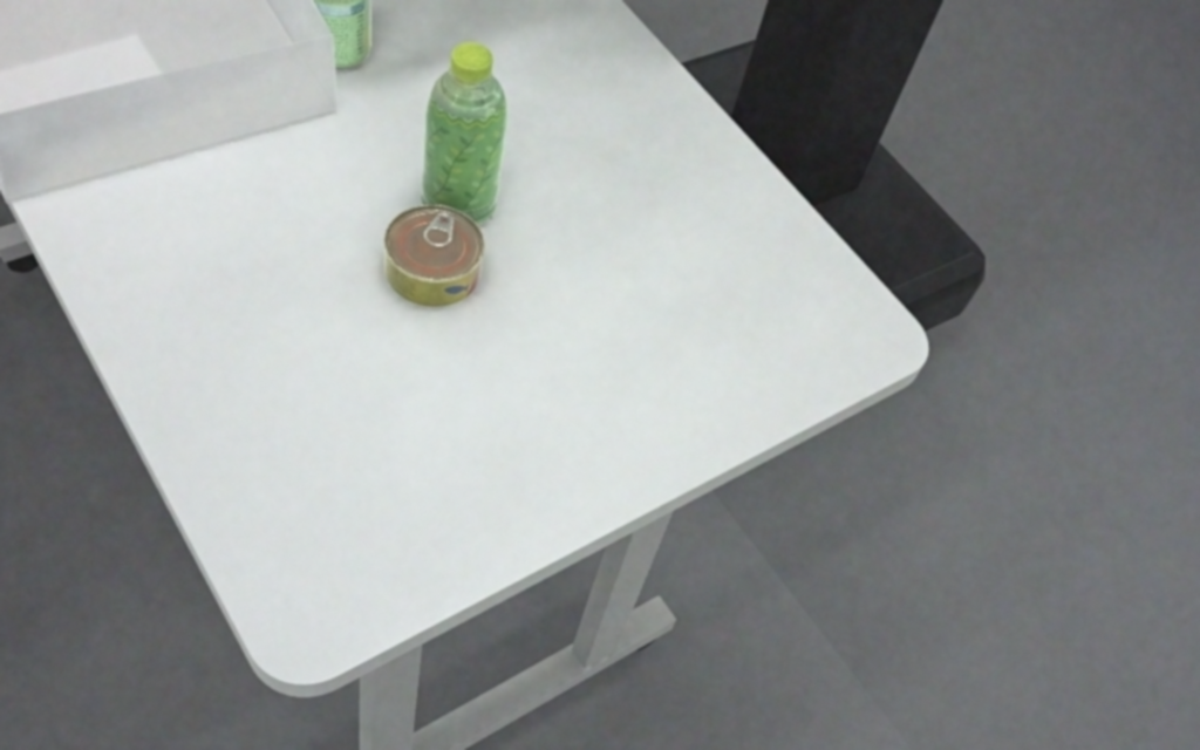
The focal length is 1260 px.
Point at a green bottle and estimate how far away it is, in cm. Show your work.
Location: (450, 135)
Edge pixels: (424, 142), (503, 150)
Apparent span = √((503 − 424)² + (150 − 142)²) = 79 px
Physical span ≈ 6.0 cm
Distance = focal length × physical span / apparent span = 1260 × 6.0 / 79 = 95.7 cm
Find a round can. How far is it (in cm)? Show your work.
Location: (420, 270)
Edge pixels: (384, 256), (482, 256)
Apparent span = 482 − 384 = 98 px
Physical span ≈ 7.3 cm
Distance = focal length × physical span / apparent span = 1260 × 7.3 / 98 = 93.9 cm
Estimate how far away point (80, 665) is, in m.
1.541
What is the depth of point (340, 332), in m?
0.927
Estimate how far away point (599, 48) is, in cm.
115.5
